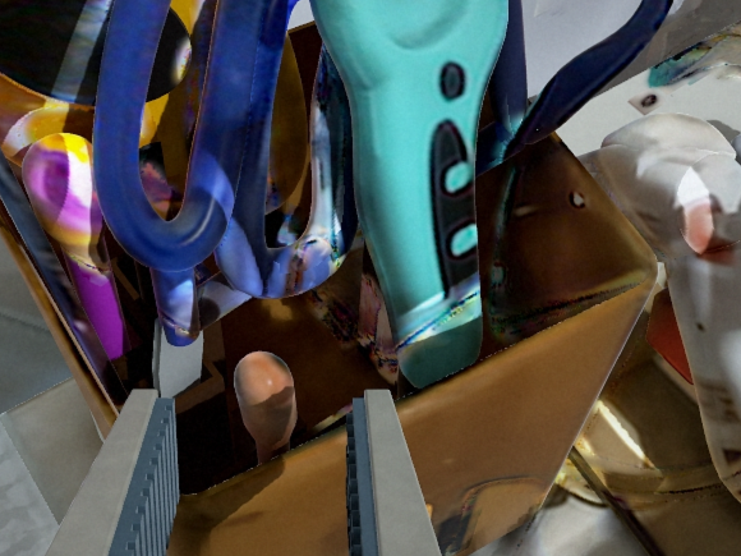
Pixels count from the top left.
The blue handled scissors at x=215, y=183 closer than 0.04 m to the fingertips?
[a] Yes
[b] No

b

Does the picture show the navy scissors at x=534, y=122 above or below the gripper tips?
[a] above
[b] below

a

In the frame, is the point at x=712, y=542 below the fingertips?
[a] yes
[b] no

a

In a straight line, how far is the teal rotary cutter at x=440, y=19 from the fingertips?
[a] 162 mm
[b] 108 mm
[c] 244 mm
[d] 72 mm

b

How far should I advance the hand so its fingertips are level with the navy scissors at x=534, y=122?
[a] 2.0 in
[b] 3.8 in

b

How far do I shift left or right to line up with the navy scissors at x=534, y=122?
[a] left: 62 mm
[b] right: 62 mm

b

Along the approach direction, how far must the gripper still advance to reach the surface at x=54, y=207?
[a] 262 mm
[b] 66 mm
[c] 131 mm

b

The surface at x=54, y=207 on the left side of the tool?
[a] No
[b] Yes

b

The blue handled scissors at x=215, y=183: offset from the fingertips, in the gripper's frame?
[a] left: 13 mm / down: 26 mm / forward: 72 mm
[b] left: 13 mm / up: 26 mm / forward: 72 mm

b

